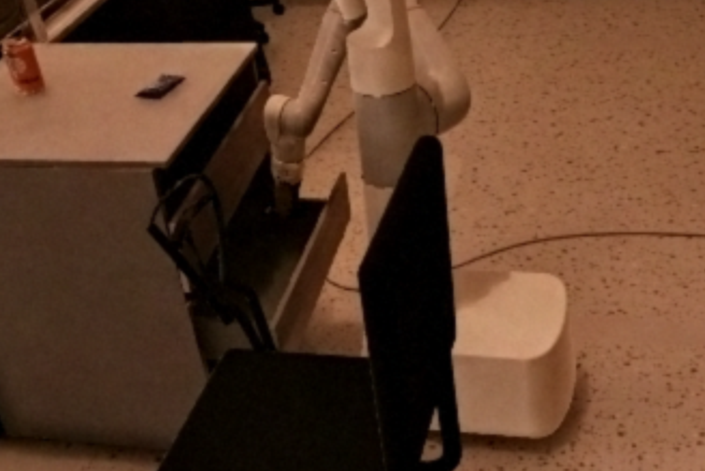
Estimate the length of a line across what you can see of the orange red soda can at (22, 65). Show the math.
Real size ≈ 13.1 cm
Opposite edges: (13, 36), (32, 94)
Size in the image = √((32 − 13)² + (94 − 36)²) = 61 px
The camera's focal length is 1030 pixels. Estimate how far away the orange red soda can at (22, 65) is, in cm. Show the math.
Distance = focal length × real size ÷ size in the image = 1030 × 13.1 ÷ 61 = 221.2 cm
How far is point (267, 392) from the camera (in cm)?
200.9
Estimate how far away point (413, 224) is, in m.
1.550
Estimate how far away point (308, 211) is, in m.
2.706
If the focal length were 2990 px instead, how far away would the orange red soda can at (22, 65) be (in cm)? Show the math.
Distance = focal length × real size ÷ size in the image = 2990 × 13.1 ÷ 61 = 642.1 cm
